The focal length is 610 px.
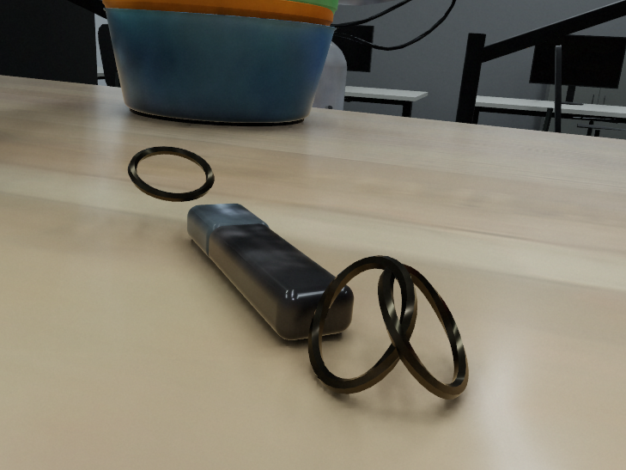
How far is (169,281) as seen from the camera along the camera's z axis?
0.103 m

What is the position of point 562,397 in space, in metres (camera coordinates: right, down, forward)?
(0.031, 0.020, 0.077)

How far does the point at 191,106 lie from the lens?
28.2cm

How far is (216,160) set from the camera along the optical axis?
0.683 ft

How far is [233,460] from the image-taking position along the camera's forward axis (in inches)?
2.38

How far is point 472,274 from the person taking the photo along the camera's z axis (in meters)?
0.118

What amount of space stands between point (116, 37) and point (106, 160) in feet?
0.400

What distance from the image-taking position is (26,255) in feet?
0.357

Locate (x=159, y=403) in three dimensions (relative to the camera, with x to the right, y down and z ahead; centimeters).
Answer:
(-1.7, 1.9, 6.9)

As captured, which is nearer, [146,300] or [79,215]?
[146,300]

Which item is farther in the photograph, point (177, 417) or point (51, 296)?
point (51, 296)

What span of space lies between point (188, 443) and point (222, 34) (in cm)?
23.4

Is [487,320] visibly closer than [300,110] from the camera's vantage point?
Yes

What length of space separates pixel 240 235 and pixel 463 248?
53 mm

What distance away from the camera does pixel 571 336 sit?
9.5cm

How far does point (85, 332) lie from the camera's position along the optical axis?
0.273 feet

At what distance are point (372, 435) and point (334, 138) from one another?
8.73 inches

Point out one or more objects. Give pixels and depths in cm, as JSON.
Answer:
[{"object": "blue bowl", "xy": [168, 81], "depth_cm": 27.9}, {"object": "key fob", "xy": [295, 293], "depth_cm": 8.3}]
